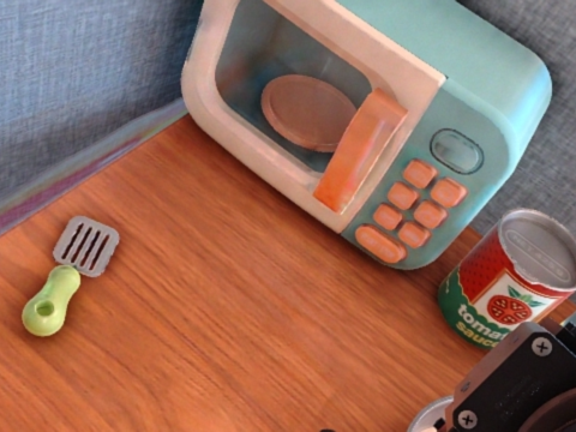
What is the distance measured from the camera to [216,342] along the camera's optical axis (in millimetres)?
420

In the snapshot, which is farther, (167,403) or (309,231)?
(309,231)

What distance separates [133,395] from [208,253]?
11.4 cm

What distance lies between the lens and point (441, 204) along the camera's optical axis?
1.476ft

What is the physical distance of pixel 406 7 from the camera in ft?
1.463

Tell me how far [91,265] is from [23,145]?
12.7cm

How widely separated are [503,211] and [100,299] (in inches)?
12.85

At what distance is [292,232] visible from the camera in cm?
49.9

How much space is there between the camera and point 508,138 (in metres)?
0.404

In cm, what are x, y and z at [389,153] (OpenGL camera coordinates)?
(6.6, 4.1, -44.7)

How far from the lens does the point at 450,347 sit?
48.3 centimetres

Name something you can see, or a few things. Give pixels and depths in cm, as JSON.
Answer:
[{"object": "tomato sauce can", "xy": [475, 288], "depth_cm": 46.6}]

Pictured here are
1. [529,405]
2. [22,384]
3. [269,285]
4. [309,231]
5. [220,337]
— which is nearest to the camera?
[529,405]

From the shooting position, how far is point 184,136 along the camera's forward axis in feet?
1.714

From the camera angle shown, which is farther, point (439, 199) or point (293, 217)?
point (293, 217)

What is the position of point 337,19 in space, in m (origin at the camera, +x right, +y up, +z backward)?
(0.030, 0.119, -0.415)

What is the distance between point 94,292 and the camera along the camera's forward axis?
412mm

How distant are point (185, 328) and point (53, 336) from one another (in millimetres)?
79
